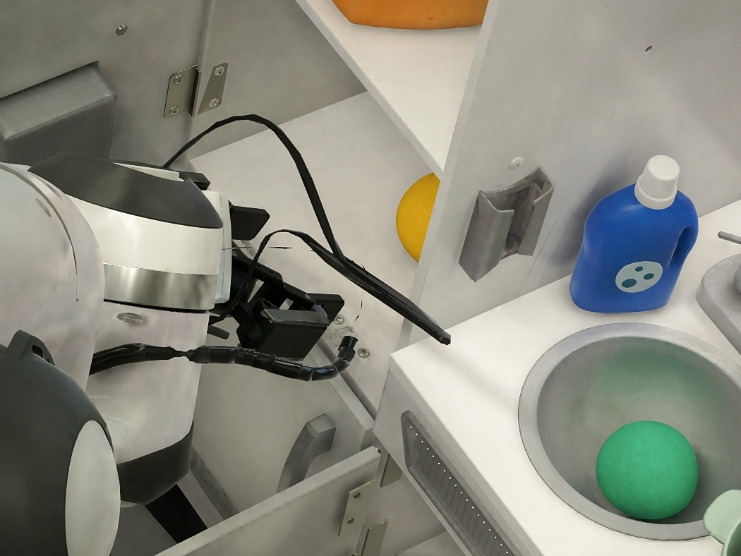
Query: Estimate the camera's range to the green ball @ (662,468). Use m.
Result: 1.85
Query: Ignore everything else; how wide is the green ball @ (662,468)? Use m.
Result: 0.06
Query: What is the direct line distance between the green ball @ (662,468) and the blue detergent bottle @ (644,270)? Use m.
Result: 0.12
